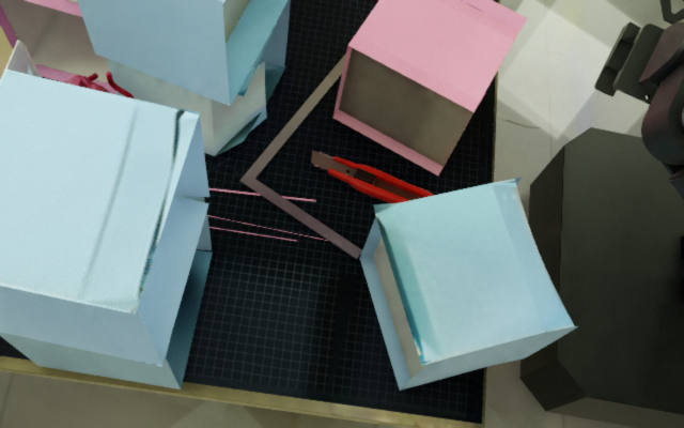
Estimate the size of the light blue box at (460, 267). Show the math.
Actual span ≈ 19.2 cm
Endpoints: (438, 194), (490, 365)
Span in the image = √((490 − 438)² + (365 − 194)²) = 179 px
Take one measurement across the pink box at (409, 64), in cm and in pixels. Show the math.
Actual span ≈ 15.2 cm
Endpoints: (354, 34), (478, 103)
Span in the image = √((478 − 354)² + (103 − 34)²) = 142 px
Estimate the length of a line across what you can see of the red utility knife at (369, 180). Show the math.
Actual span ≈ 3.4 cm
Endpoints: (364, 193), (374, 168)
Span in the image = √((374 − 364)² + (193 − 168)²) = 27 px
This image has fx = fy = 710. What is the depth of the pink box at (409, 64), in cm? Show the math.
Distance from the camera = focal length × actual span / span in the image = 710 × 15.2 / 142 = 76.0 cm
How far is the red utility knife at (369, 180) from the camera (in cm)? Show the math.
Distance from the camera = focal length × actual span / span in the image = 710 × 3.4 / 27 = 89.4 cm
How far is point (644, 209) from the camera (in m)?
1.544
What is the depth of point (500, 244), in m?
0.693
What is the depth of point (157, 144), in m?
0.515
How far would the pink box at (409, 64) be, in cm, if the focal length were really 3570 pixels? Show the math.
Distance from the camera = focal length × actual span / span in the image = 3570 × 15.2 / 142 = 382.1 cm
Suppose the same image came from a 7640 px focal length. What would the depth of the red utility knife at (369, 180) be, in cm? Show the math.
Distance from the camera = focal length × actual span / span in the image = 7640 × 3.4 / 27 = 962.1 cm
